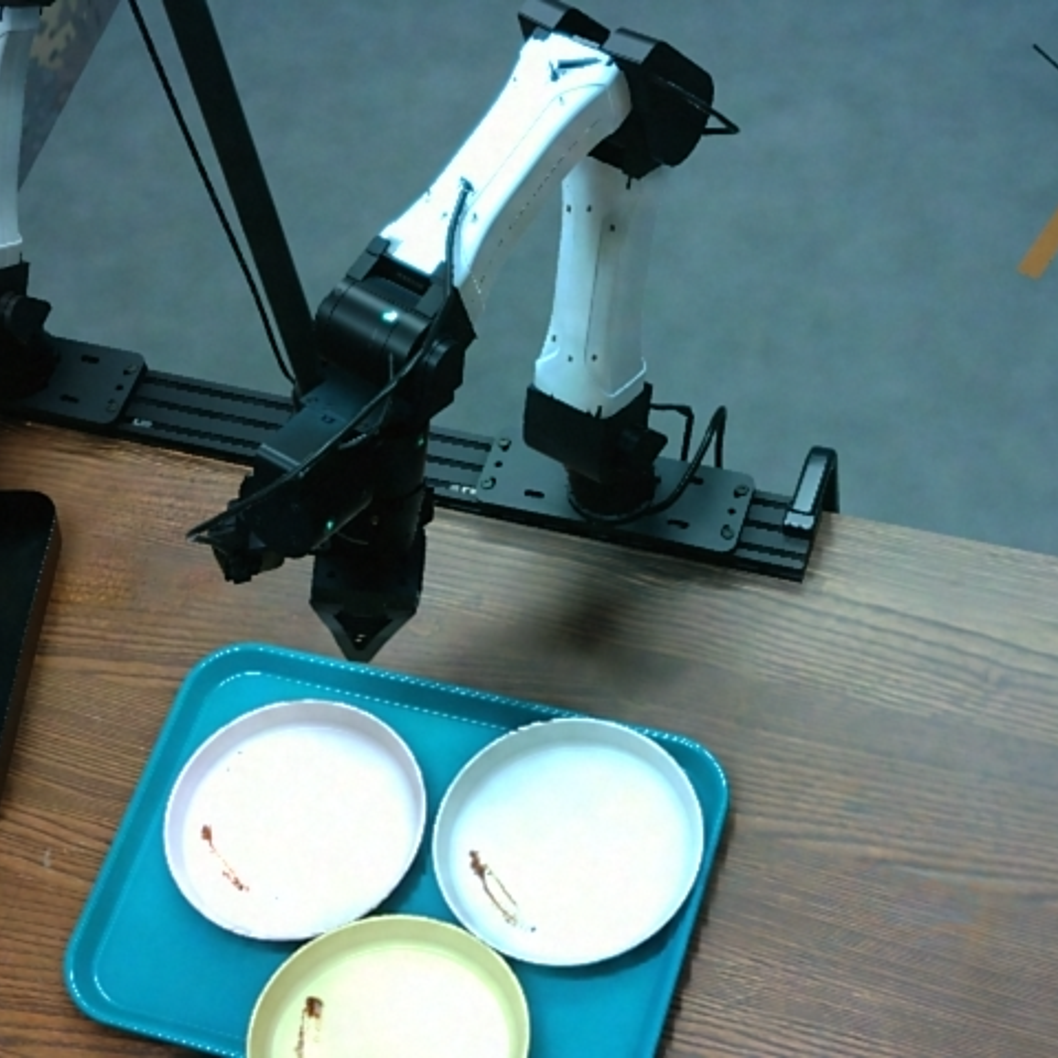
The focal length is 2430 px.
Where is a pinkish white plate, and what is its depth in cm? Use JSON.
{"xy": [296, 832], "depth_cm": 170.2}
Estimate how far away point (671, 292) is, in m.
2.862
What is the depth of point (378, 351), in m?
1.386
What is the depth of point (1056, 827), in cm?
163.6
